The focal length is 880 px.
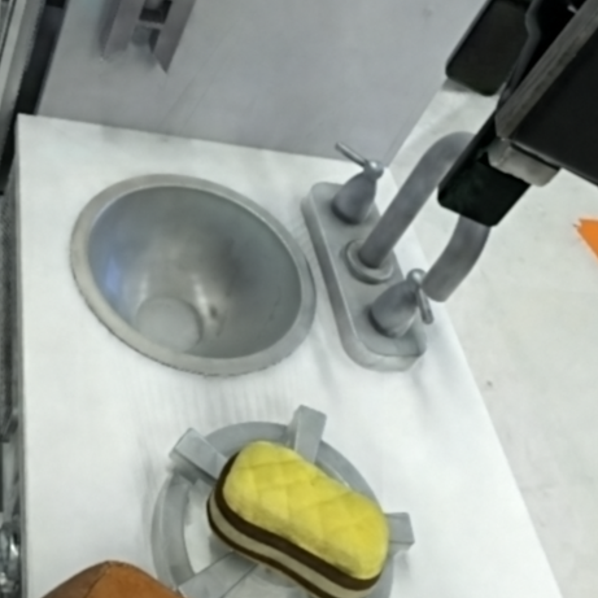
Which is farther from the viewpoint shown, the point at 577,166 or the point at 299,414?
the point at 299,414

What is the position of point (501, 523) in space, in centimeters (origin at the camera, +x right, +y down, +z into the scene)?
(12.4, 13.4, 55.1)

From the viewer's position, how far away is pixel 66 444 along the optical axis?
1.542ft

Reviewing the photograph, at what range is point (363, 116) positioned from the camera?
26.71 inches

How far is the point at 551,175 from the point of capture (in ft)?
0.78

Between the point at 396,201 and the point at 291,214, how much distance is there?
103 millimetres

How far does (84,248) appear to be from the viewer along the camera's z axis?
1.797 ft

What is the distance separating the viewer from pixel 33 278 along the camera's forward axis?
0.52 meters

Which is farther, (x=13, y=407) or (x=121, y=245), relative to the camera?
(x=121, y=245)

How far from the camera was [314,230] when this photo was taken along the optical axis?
2.087ft

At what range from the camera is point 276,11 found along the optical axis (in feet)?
1.89

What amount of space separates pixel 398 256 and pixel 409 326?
0.315ft

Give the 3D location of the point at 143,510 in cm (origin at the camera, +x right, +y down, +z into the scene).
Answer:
(-7.8, 10.5, 46.5)

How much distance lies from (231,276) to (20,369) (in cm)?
19.2

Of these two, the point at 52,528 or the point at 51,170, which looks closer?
the point at 52,528

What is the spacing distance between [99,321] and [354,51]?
26.6cm

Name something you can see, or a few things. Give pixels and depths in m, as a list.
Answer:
- gray sink bowl [217, 295]: 0.644 m
- tap knob [358, 203]: 0.629 m

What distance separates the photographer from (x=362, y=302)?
1.958 feet
